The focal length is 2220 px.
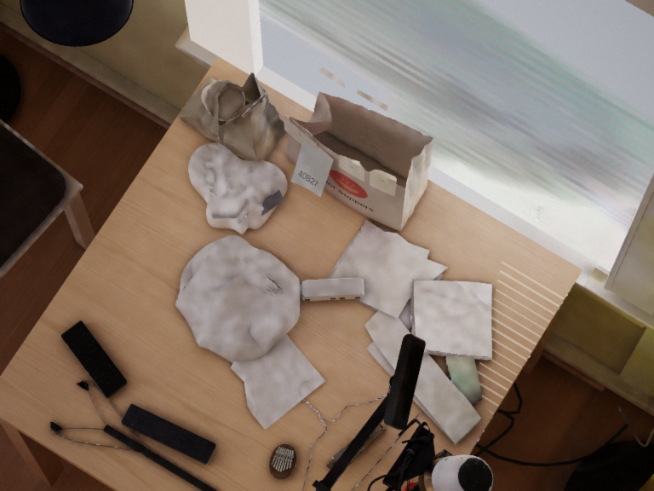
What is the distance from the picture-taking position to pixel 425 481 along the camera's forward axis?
13.988 ft

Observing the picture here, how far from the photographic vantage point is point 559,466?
526.1 cm

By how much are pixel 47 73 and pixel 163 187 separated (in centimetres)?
99.5

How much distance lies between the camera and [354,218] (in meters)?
4.655

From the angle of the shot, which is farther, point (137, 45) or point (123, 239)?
point (137, 45)

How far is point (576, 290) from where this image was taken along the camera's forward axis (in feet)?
16.038

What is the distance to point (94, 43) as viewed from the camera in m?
4.223

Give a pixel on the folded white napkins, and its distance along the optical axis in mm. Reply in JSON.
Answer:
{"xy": [437, 315], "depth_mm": 4578}

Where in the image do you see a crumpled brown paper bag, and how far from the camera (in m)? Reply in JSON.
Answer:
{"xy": [245, 132], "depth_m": 4.569}

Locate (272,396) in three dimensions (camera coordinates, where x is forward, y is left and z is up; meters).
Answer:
(4.541, 0.111, -0.309)

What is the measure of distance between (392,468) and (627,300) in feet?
2.290

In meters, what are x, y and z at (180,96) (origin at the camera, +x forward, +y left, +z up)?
(5.342, 0.351, 0.357)

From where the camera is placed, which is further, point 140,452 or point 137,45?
point 137,45

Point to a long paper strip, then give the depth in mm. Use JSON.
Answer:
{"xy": [445, 394], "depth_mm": 4517}

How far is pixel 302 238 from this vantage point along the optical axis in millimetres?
4642

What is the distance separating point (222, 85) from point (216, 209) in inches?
10.42

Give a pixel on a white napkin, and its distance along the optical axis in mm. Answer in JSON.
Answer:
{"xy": [261, 378], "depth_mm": 4551}

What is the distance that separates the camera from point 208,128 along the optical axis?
4.640 meters

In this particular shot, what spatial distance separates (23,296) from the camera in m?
5.383

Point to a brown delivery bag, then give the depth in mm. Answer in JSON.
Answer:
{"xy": [364, 177], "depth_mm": 4431}

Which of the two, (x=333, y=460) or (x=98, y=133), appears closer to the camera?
(x=333, y=460)

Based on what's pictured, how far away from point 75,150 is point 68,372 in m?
1.062
